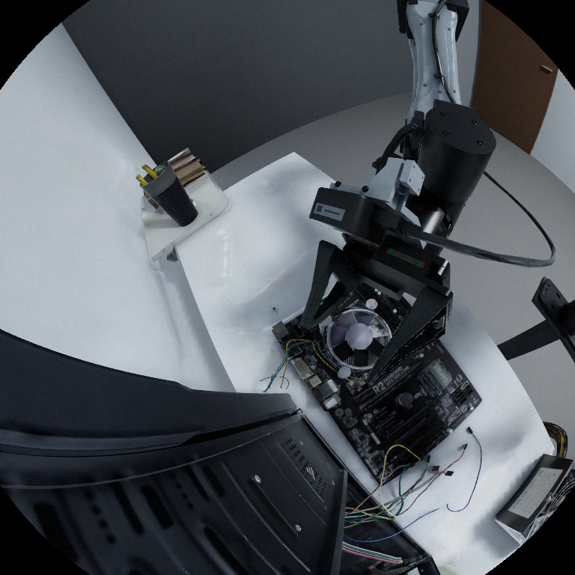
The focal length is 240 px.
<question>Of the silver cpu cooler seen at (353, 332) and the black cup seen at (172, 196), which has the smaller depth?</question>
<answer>the silver cpu cooler</answer>
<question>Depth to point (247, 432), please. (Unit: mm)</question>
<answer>approximately 154 millimetres</answer>
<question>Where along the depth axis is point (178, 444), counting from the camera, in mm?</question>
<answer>approximately 99 millimetres</answer>
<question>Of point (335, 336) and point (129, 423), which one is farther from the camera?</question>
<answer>point (335, 336)</answer>
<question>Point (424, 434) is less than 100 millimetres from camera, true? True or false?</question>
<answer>false</answer>
